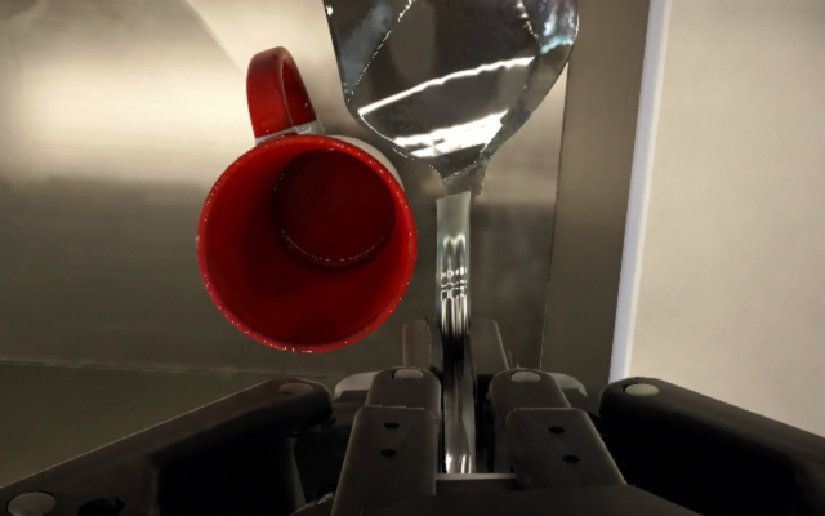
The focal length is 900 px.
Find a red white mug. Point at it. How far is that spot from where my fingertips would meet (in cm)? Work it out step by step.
Where the fingertips would meet: at (453, 364), depth ≈ 20.0 cm
Red white mug: at (272, 272), depth ≈ 42.4 cm
Ahead = object depth − fingertip depth = 42.4 − 20.0 = 22.4 cm
Right of the fingertips ≈ -7.5 cm
Down from the fingertips ≈ -1.7 cm
Straight-line distance = √(ahead² + right² + down²) = √(22.4² + (-7.5)² + (-1.7)²) = 23.7 cm
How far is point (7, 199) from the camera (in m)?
0.471
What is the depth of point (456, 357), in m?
0.192
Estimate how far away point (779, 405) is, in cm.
32.0
